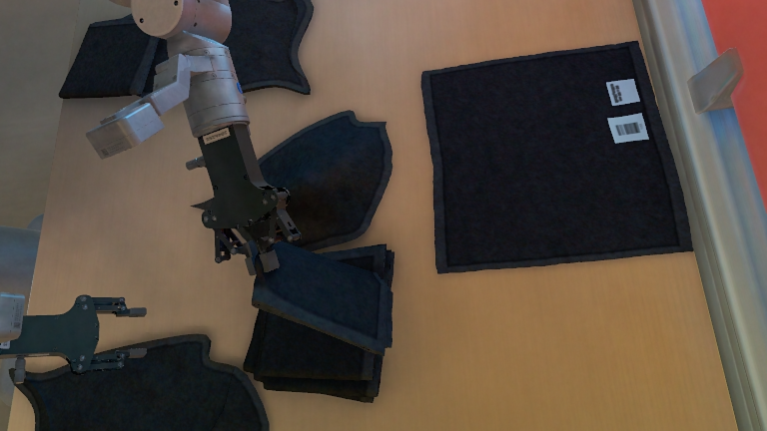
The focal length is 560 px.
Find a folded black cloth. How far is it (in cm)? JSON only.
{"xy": [336, 299], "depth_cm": 59.1}
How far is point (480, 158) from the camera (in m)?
0.770
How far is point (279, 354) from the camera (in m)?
0.679
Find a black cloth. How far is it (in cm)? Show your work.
Pixel: (597, 143)
Edges: (433, 168), (670, 145)
Size in pixels = sqrt((670 - 433)^2 + (168 - 145)^2) = 238 px
Physical size: about 30.9 cm
Depth = focal length * physical size / size in pixels = 560 * 30.9 / 238 = 72.7 cm
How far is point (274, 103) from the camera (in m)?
0.862
